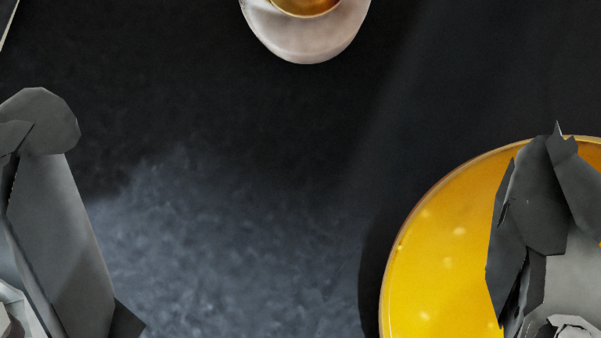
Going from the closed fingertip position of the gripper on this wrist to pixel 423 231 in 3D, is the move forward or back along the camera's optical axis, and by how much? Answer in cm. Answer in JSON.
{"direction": "forward", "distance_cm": 7.6}

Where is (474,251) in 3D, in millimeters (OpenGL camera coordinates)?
(56, -26, -208)

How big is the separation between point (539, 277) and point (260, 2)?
0.299 feet

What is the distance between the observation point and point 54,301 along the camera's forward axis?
0.101 metres

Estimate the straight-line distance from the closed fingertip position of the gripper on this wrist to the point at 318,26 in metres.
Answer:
0.038

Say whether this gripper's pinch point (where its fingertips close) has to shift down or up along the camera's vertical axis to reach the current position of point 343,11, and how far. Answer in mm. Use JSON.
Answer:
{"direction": "up", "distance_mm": 35}

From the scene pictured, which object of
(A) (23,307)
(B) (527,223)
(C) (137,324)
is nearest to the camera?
(A) (23,307)

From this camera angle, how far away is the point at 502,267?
0.110 meters

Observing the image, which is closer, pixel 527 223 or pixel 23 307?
pixel 23 307

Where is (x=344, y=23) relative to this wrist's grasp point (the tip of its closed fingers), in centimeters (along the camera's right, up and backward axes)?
(1.1, 3.2, -2.4)

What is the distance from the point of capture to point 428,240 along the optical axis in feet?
0.684

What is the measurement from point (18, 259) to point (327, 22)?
92 millimetres

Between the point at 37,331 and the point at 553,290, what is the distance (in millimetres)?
74

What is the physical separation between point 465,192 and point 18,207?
14.8cm

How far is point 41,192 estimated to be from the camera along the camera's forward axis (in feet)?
0.317

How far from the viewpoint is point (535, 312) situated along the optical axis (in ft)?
0.309

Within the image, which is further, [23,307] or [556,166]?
[556,166]

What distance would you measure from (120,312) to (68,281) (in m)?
0.025

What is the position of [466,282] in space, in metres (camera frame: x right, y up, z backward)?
(0.054, -0.036, -0.210)

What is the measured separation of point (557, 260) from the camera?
10.1 centimetres

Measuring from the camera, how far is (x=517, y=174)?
0.376 ft

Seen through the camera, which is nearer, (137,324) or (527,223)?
(527,223)

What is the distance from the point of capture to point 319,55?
17.3cm

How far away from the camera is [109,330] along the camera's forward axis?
4.99 inches

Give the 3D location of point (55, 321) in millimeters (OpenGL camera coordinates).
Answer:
(-39, -24, -103)

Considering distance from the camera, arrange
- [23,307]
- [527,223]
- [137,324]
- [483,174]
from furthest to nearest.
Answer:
[483,174] → [137,324] → [527,223] → [23,307]
